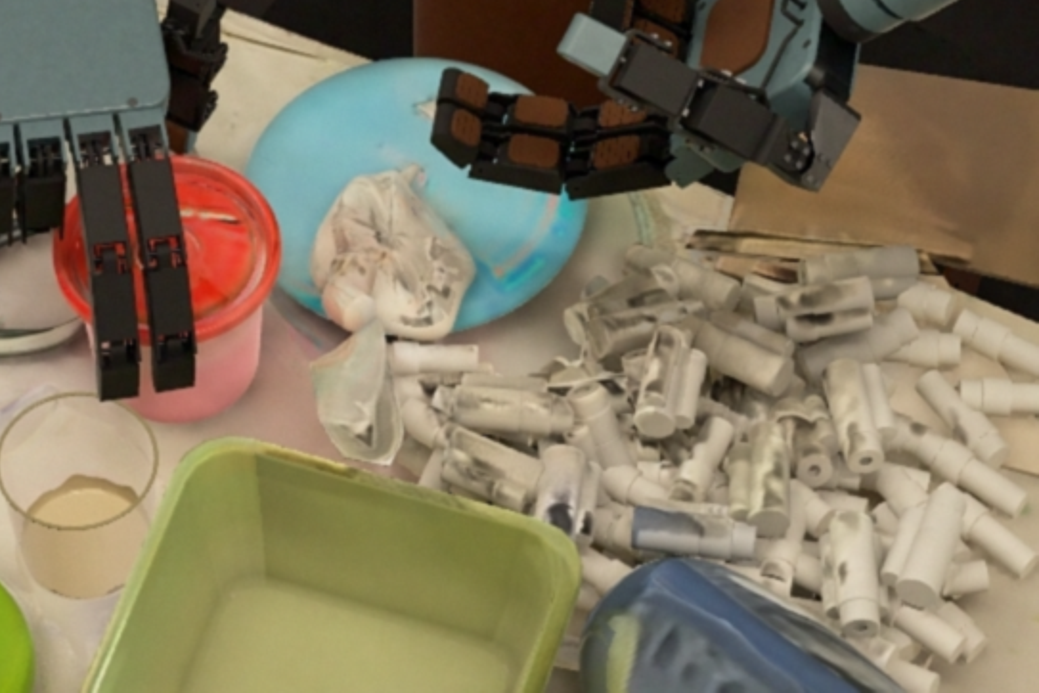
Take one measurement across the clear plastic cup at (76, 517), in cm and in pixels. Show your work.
Real size ~ 10.6 cm
Edge pixels: (76, 392), (76, 600)
Size in pixels = 600 - 392 = 208 px
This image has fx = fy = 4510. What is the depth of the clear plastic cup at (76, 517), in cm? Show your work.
Depth = focal length * real size / size in pixels = 4510 * 10.6 / 208 = 229.8 cm
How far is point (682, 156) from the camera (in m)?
2.13
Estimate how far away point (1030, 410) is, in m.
2.33
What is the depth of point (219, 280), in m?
2.28
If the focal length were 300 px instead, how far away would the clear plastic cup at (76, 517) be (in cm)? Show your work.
Depth = focal length * real size / size in pixels = 300 * 10.6 / 208 = 15.3 cm
